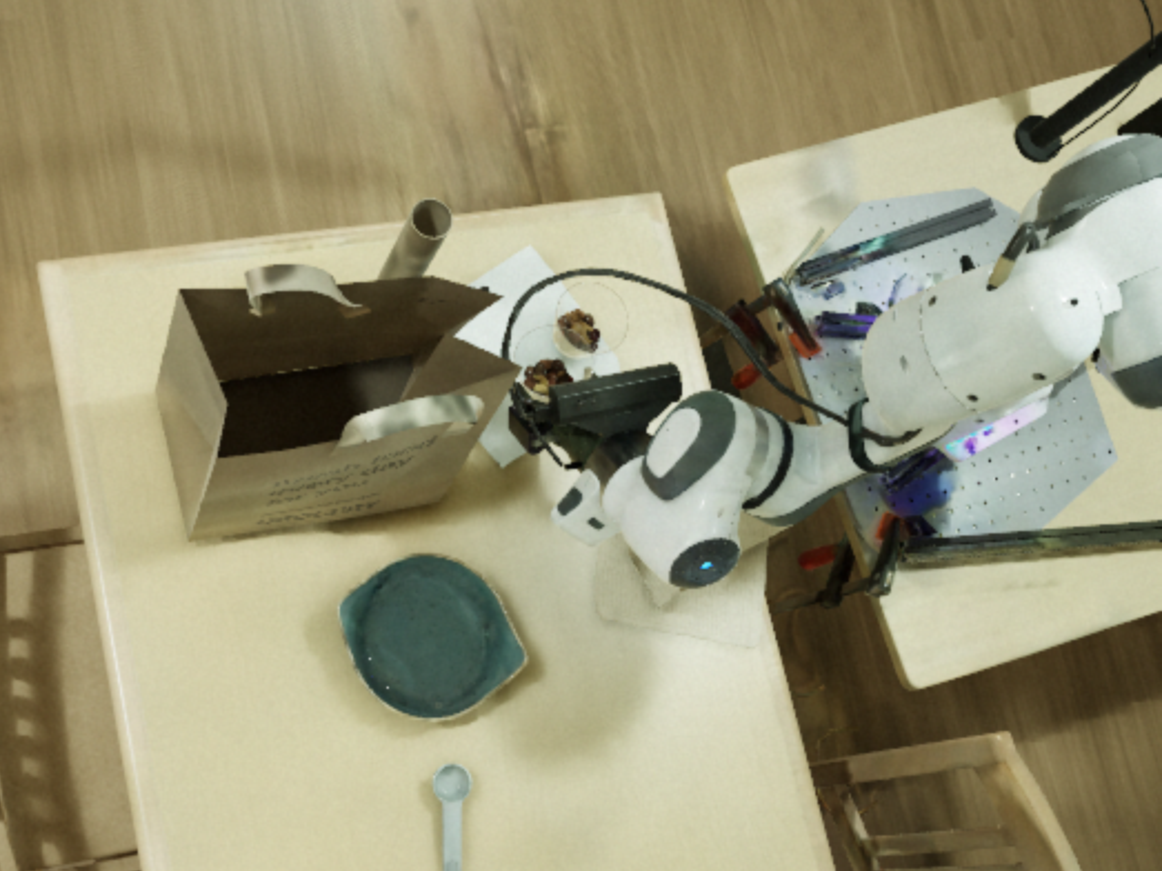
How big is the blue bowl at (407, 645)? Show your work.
Actual span ≈ 18.4 cm
Edges: (391, 561), (467, 713)
Apparent span = √((467 - 391)² + (713 - 561)²) = 170 px
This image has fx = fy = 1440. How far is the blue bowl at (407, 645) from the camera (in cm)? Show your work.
Depth = focal length · actual span / apparent span = 1440 · 18.4 / 170 = 155.9 cm
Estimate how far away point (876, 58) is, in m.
2.876
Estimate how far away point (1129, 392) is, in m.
1.129
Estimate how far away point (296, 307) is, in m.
1.350
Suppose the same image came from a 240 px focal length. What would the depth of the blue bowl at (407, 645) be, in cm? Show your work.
Depth = focal length · actual span / apparent span = 240 · 18.4 / 170 = 26.0 cm
